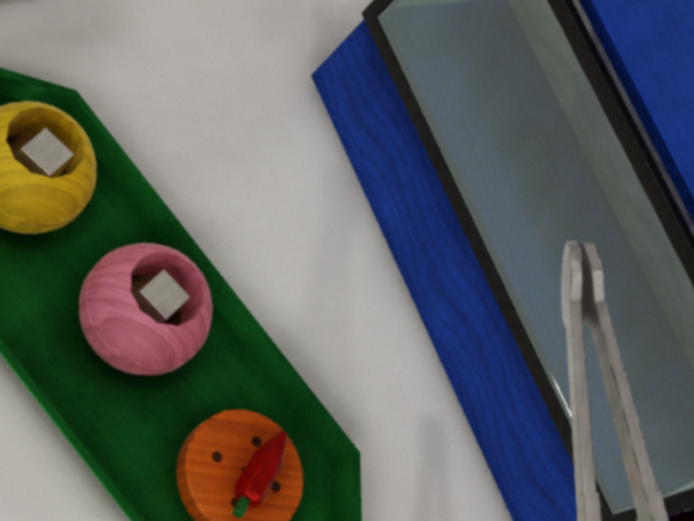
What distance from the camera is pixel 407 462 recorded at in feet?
1.193

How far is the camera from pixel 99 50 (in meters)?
0.366

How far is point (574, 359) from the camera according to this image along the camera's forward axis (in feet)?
0.775

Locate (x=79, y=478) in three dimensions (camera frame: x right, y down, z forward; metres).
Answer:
(-0.071, 0.057, 0.306)

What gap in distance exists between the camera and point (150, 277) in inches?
12.61

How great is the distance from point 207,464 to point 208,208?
86 mm

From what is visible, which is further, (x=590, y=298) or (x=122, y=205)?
(x=122, y=205)

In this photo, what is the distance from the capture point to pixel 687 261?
0.299m

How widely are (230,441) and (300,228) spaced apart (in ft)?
0.281

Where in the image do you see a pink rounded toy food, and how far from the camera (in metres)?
[110,322], 0.300 metres

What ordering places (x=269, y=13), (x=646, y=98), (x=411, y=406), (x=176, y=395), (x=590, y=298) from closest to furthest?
(x=590, y=298)
(x=646, y=98)
(x=176, y=395)
(x=411, y=406)
(x=269, y=13)

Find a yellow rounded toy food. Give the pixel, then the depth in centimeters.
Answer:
[0,198], 30.1 centimeters

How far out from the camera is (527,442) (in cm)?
36.2

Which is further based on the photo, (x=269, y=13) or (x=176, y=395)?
(x=269, y=13)

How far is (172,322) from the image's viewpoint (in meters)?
0.317

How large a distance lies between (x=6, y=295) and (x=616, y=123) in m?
0.168

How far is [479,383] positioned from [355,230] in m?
0.066

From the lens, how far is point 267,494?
0.320 metres

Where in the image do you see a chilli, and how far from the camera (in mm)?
[257,477], 312 mm

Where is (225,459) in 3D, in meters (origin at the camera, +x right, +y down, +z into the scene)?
(-0.033, 0.054, 0.318)
